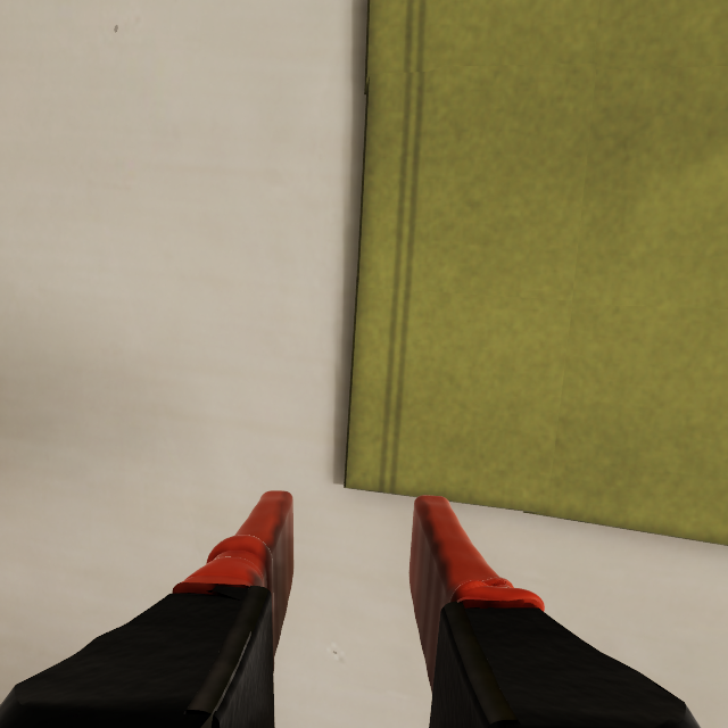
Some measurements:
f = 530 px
the point at 412,390 lateral offset from jaws: 19 mm to the right
the point at 436,129 side relative to gripper (left/right): right
gripper centering move for the point at 64,544: 130 mm to the left / 75 mm down
the point at 64,544 approach depth from fingertips: 92 mm
TCP to the point at 436,129 along tool axis: 93 mm
